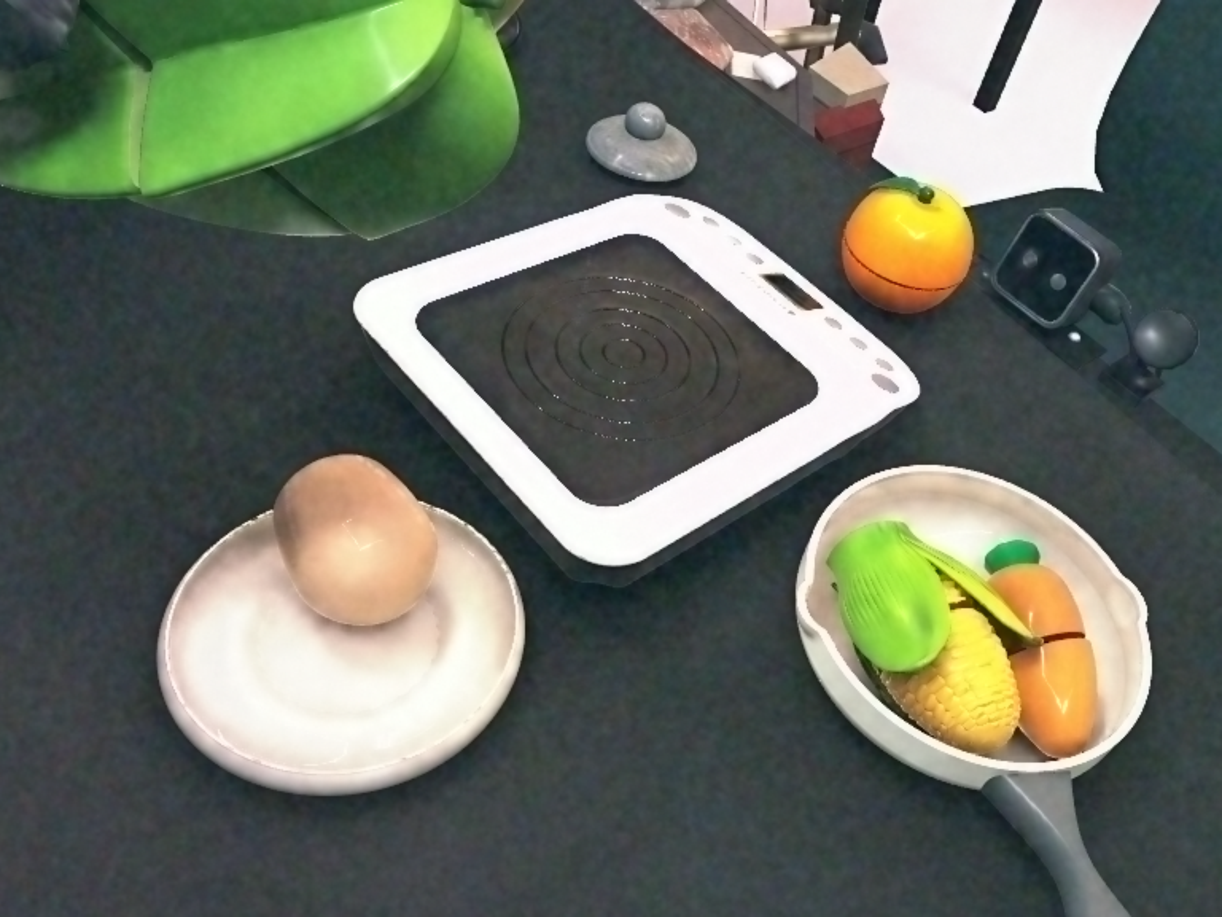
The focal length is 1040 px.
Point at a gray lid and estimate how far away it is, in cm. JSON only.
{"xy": [648, 142], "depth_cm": 52.0}
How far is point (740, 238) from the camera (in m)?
0.467
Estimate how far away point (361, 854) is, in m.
0.281
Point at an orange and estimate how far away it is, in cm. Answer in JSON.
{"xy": [941, 236], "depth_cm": 45.5}
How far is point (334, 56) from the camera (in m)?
0.100
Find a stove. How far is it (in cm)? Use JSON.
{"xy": [587, 395], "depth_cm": 36.6}
